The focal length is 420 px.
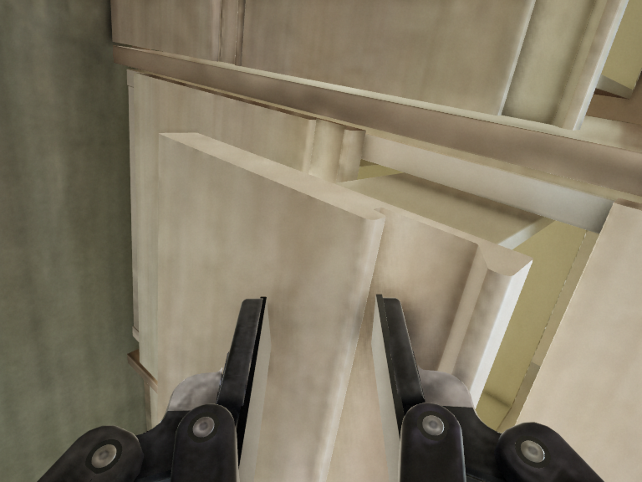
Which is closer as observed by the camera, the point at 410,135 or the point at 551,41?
the point at 551,41

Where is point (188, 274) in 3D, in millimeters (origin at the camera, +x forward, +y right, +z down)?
(184, -58, 15)

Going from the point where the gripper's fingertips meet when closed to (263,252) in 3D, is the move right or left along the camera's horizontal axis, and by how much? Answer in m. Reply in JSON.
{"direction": "left", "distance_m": 0.020}

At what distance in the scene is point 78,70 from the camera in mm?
465

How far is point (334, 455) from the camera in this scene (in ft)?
0.54

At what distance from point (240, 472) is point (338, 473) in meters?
0.10

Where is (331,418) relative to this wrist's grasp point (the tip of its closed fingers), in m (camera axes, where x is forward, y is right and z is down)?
(0.012, 0.004, 0.037)

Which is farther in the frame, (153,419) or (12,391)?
(153,419)

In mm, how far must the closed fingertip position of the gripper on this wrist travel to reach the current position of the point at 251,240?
40

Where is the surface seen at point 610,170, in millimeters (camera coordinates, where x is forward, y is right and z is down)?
(199, 138, -34)

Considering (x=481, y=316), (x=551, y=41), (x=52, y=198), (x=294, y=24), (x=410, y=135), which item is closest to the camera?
(x=481, y=316)

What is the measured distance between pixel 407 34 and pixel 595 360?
8.16 inches

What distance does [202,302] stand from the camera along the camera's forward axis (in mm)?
181

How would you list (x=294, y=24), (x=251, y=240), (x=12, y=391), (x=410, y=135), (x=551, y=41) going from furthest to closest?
(x=12, y=391), (x=294, y=24), (x=410, y=135), (x=551, y=41), (x=251, y=240)

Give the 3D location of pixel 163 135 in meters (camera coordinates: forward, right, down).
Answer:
(0.176, -0.066, -0.044)

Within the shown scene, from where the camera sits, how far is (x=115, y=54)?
482 mm

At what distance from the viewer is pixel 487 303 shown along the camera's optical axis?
0.10m

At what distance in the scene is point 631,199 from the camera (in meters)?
0.22

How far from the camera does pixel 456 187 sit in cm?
26.4

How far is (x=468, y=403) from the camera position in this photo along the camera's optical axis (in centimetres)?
9.7

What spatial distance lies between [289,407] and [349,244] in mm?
72

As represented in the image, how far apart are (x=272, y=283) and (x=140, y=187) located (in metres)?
0.41

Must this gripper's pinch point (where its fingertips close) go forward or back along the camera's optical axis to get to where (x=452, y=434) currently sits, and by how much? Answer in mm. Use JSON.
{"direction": "back", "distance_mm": 47}

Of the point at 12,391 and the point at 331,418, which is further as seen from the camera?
the point at 12,391

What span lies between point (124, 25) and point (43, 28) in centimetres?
7.7

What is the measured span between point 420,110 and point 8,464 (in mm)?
697

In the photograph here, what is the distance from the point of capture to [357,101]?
0.28 m
